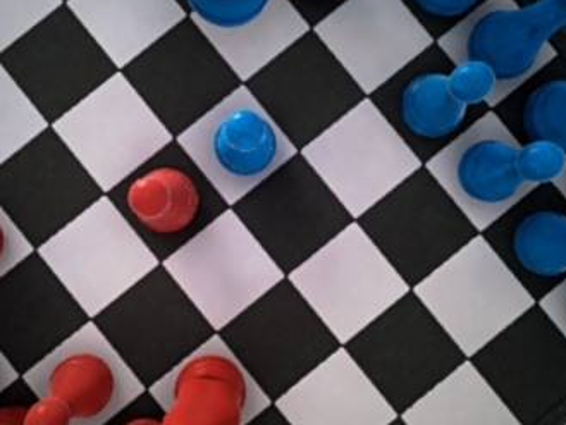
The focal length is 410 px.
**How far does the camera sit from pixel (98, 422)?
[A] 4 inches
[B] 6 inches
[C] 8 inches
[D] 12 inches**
A

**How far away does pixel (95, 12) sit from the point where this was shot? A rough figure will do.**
4 inches

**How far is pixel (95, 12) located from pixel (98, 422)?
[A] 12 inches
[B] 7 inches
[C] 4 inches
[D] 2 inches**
C

